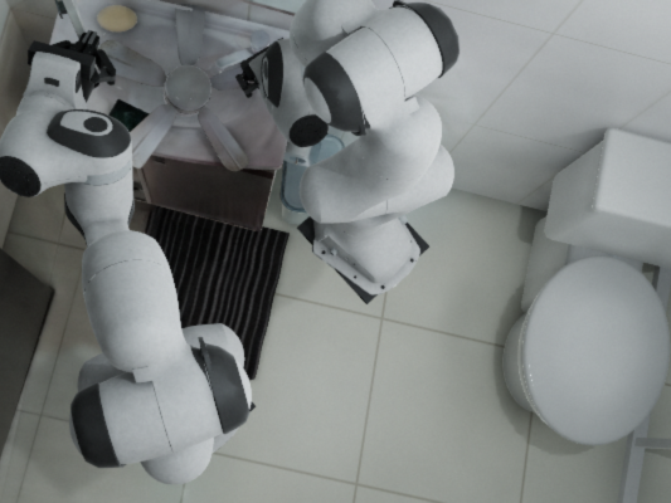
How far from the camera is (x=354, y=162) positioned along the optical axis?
1471 mm

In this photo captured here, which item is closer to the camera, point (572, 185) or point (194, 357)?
point (194, 357)

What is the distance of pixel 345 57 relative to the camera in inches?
49.56

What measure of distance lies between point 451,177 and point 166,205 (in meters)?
1.162

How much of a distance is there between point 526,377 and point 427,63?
1289 mm

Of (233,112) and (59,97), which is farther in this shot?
(233,112)

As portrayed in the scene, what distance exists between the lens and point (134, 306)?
1.132 meters

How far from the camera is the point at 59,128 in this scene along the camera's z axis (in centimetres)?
132.2

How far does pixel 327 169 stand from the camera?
1.544m

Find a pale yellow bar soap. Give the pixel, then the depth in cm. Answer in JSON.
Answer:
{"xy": [113, 15], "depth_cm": 199.0}

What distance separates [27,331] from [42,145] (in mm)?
1309

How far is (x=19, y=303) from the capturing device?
2.351 metres

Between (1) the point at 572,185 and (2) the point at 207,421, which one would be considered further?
(1) the point at 572,185

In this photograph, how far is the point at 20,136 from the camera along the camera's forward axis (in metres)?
1.317

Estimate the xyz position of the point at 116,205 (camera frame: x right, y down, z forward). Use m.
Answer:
(-0.311, -0.065, 1.395)

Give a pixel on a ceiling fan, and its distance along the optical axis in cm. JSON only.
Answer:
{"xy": [183, 92], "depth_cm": 192.4}

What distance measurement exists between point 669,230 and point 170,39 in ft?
3.806

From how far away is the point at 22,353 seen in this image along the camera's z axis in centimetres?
252.6

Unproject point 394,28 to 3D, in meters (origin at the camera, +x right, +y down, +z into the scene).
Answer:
(0.076, -0.288, 1.272)
